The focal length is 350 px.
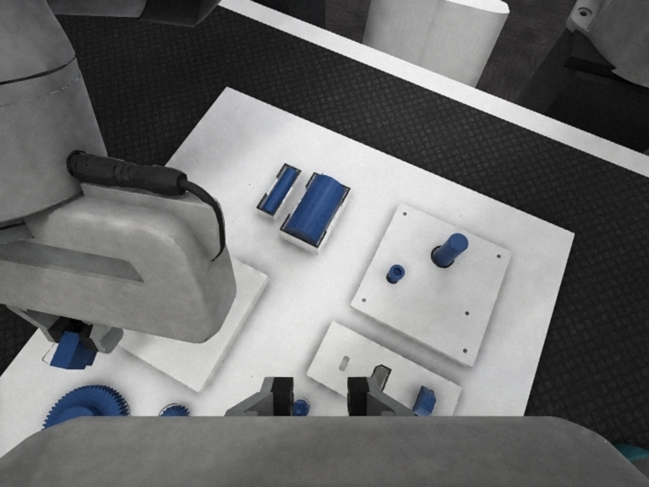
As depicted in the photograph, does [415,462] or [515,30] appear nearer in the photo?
[415,462]

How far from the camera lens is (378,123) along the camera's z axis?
377 millimetres

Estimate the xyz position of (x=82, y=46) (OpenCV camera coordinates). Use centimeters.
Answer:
(-28.9, -23.6, 41.6)

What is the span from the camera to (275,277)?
31.0cm

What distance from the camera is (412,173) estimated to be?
0.347 metres

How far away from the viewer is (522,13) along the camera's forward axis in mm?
1495

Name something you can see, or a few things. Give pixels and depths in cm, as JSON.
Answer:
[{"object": "thin blue rod", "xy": [277, 195], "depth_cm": 32.4}, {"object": "large blue cylinder", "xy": [318, 213], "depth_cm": 29.9}, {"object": "small blue block", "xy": [428, 396], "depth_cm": 25.5}]

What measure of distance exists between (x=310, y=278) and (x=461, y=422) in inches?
7.73

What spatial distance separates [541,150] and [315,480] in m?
0.388

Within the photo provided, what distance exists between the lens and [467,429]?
12.3 centimetres

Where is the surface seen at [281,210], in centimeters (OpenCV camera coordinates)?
(-4.1, -3.1, 33.2)

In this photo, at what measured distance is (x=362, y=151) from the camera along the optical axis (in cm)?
35.6

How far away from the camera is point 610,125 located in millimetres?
443

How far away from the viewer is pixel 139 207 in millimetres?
145

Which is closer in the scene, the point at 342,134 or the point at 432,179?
the point at 432,179

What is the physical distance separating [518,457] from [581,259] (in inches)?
11.18

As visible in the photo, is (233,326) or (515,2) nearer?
(233,326)

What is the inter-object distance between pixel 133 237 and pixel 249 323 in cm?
17.4
